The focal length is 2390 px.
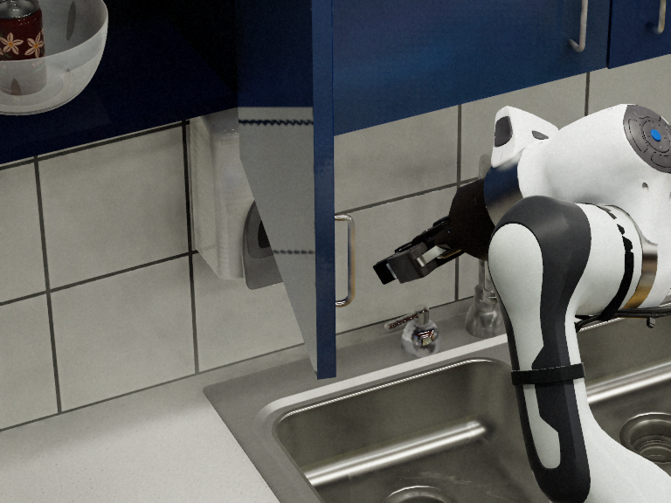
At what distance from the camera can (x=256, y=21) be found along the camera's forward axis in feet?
8.031

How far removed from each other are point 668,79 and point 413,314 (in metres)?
0.506

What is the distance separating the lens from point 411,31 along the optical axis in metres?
2.703

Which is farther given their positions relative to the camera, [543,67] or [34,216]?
[34,216]

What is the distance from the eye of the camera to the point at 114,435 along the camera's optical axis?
10.502 feet

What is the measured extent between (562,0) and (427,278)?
723mm

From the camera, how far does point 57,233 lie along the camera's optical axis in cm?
308.6

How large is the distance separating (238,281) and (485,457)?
43.3 centimetres

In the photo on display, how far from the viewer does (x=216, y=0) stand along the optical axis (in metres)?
2.646

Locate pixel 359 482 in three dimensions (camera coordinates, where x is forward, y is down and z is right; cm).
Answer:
(330.7, 32.0, 3.3)

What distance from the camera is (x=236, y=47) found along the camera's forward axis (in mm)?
2614

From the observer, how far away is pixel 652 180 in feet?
6.704

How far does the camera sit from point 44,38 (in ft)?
8.686

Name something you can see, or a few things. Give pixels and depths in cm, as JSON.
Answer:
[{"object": "faucet handle", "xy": [421, 310], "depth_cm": 331.3}, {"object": "cupboard door", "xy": [305, 180], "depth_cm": 226.8}]

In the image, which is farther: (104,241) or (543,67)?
(104,241)

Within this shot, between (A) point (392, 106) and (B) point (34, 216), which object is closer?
(A) point (392, 106)

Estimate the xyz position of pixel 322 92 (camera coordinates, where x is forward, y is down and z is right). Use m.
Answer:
(2.169, -0.145, -0.012)

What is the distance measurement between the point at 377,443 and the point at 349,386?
0.102 meters
